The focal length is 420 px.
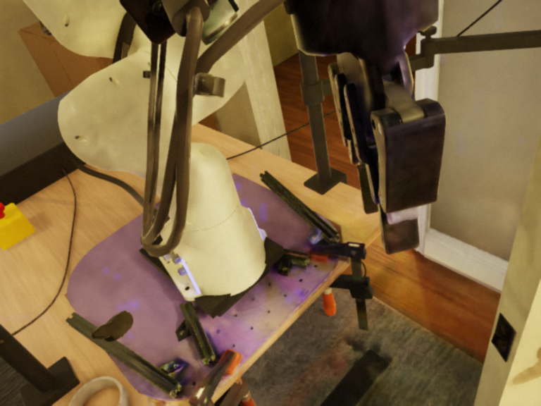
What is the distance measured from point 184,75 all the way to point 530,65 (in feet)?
3.660

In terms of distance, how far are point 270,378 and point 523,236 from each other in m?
1.215

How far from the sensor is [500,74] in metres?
1.062

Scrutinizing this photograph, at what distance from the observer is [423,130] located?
7.13 inches

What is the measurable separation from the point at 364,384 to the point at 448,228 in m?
0.625

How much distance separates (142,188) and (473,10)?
923 mm

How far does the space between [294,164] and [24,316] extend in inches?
25.49

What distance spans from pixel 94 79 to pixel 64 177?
32.24 inches

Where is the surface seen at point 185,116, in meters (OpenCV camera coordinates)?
(-0.029, -0.029, 0.142)

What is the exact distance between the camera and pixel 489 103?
112.7 cm

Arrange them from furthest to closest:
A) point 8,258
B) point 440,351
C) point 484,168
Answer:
1. point 440,351
2. point 484,168
3. point 8,258

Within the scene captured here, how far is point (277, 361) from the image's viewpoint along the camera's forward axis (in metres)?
1.451

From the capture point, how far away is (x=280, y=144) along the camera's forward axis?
2.067 m

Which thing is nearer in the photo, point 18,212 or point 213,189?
point 213,189

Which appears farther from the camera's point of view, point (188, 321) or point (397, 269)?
point (397, 269)

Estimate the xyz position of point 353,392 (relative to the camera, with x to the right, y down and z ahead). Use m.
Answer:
(0.244, 0.559, 1.239)

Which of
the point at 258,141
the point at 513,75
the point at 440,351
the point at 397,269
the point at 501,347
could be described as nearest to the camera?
the point at 501,347

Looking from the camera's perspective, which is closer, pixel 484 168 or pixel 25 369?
pixel 25 369

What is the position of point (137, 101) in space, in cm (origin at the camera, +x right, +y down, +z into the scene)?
(-14.5, -11.1, 46.0)

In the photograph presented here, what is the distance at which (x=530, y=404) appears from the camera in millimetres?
512

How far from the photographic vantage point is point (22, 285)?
0.878 metres

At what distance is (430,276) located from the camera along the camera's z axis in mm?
1593

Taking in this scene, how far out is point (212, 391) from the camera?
593 millimetres
